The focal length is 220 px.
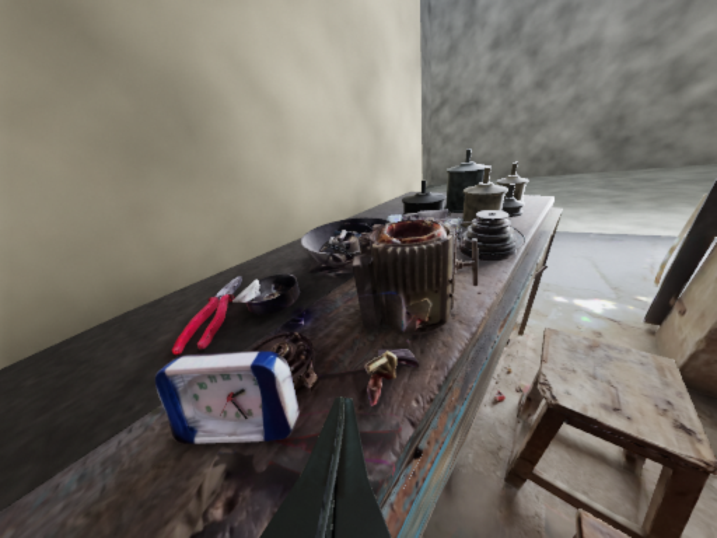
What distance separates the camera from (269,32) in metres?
0.595

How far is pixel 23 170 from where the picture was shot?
1.149ft

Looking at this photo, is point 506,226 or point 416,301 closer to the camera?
point 416,301

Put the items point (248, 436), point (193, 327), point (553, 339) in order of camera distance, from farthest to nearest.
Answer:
1. point (553, 339)
2. point (193, 327)
3. point (248, 436)

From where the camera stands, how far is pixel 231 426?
0.744ft

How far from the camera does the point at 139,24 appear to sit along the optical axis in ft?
1.369

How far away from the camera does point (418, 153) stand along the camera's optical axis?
1.367 meters

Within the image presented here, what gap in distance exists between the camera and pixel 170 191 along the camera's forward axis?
0.492 meters

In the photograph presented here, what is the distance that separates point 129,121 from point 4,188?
0.680ft

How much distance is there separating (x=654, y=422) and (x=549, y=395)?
0.582 feet

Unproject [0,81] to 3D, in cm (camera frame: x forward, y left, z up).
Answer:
(32.5, 51.7, 27.0)

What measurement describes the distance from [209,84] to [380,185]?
0.748 metres

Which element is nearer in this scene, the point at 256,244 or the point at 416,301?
the point at 416,301

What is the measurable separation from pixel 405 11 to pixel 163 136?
123.6 centimetres

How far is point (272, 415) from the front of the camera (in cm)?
20.9

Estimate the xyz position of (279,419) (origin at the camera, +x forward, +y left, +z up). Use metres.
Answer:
(0.209, 0.074, -0.140)

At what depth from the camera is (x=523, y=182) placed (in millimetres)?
719
